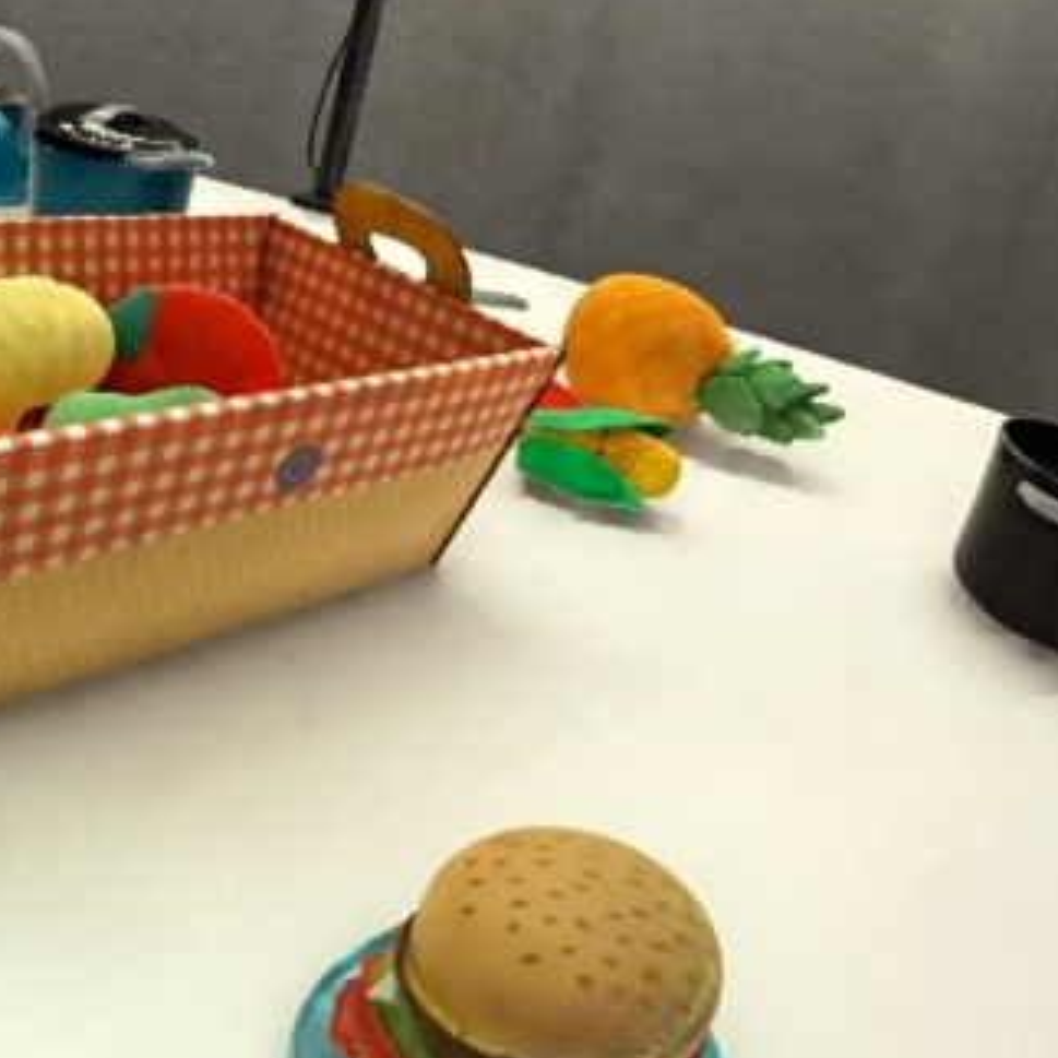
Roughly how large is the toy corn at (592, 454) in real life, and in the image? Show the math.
Actual size ≈ 7.8 cm
Edge pixels: (517, 443), (681, 468)
Size in pixels = √((681 - 517)² + (468 - 443)²) = 166 px
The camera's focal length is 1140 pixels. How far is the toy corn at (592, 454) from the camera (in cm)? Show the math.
Depth = focal length × actual size / size in pixels = 1140 × 7.8 / 166 = 53.6 cm
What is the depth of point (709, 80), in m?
1.32
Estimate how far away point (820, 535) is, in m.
0.55
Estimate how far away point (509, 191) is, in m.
1.43
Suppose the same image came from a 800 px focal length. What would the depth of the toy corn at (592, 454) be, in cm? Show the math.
Depth = focal length × actual size / size in pixels = 800 × 7.8 / 166 = 37.6 cm
